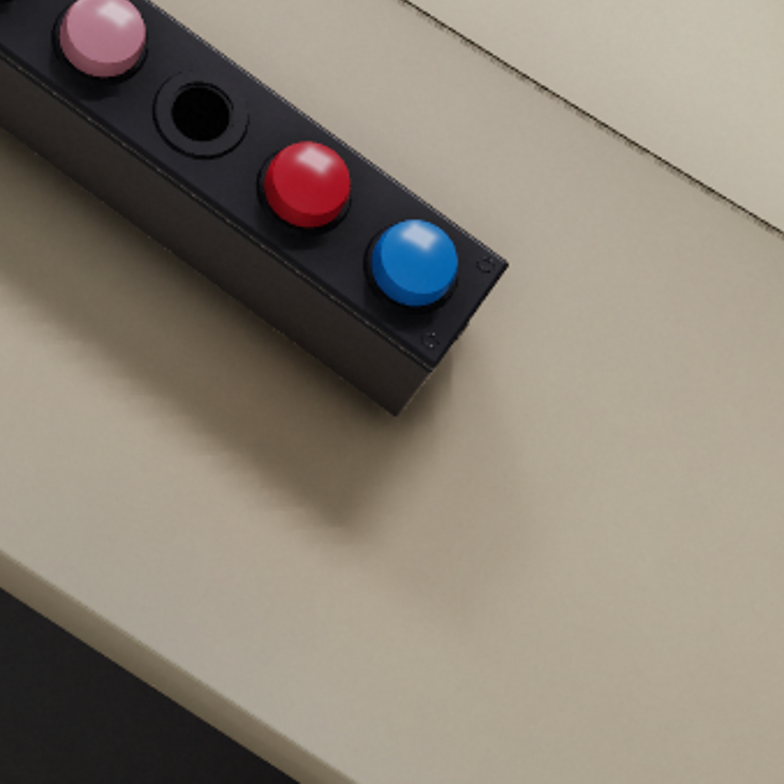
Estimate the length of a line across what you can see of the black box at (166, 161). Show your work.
Actual size ≈ 5.2 cm
Edge pixels: (125, 218), (237, 64)
Size in pixels = √((237 − 125)² + (218 − 64)²) = 190 px
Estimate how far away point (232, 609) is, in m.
0.81
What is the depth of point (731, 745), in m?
0.83
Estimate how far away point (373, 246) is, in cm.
82.1
